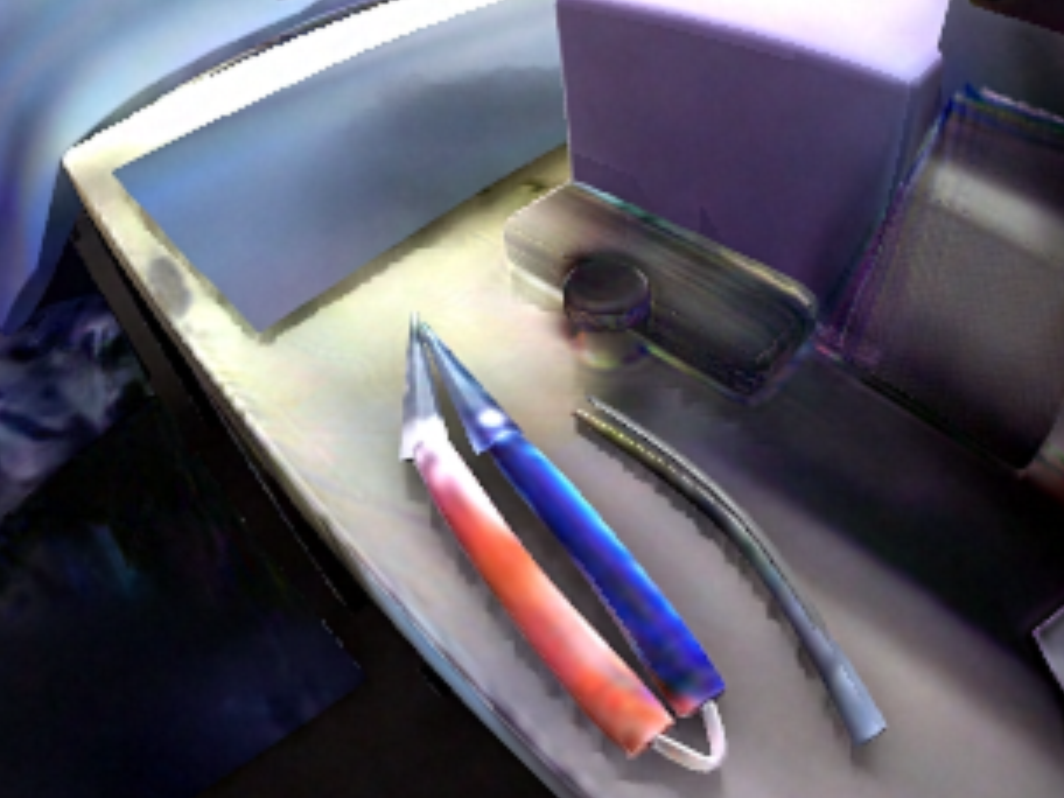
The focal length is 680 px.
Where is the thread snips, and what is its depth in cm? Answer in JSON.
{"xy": [659, 638], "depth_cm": 11.6}
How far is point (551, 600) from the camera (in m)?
0.13
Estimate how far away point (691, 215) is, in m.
0.18
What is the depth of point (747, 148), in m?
0.15
